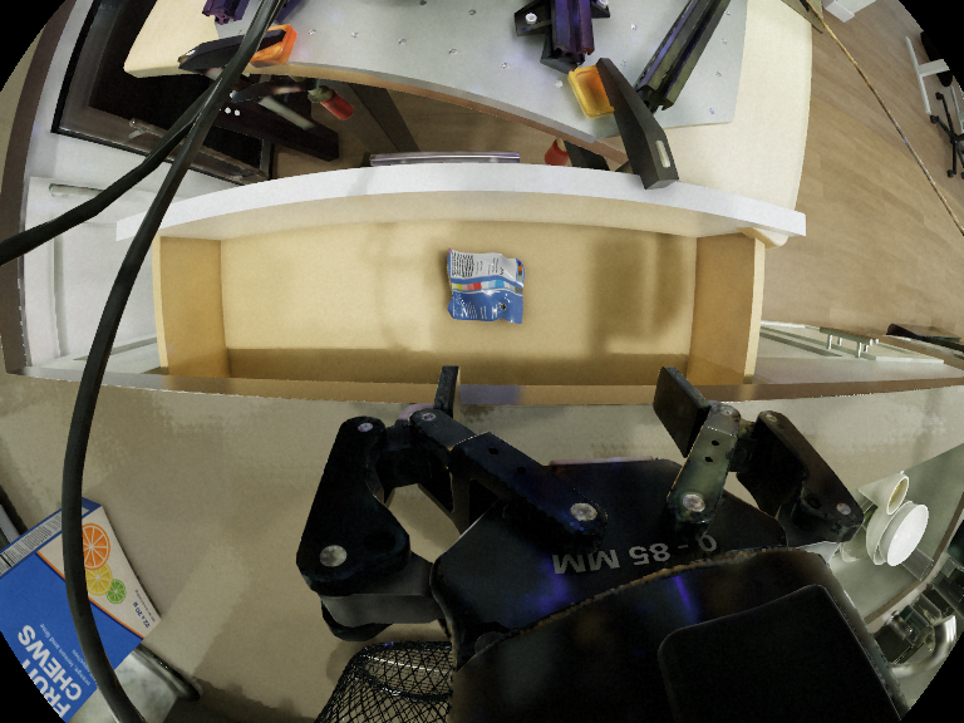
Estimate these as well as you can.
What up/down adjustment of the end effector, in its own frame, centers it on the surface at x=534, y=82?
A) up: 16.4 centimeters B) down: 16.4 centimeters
A) up: 16.4 centimeters
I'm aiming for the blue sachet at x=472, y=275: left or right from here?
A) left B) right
A) left
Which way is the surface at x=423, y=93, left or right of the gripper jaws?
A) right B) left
B) left
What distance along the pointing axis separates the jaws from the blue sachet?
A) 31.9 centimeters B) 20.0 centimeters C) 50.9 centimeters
B) 20.0 centimeters
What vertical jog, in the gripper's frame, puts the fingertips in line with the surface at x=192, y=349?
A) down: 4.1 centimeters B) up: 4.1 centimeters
A) down: 4.1 centimeters
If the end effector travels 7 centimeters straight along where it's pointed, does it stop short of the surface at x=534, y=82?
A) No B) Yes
B) Yes
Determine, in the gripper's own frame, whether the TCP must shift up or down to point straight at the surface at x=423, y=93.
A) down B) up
B) up
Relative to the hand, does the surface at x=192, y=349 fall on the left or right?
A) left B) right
A) left
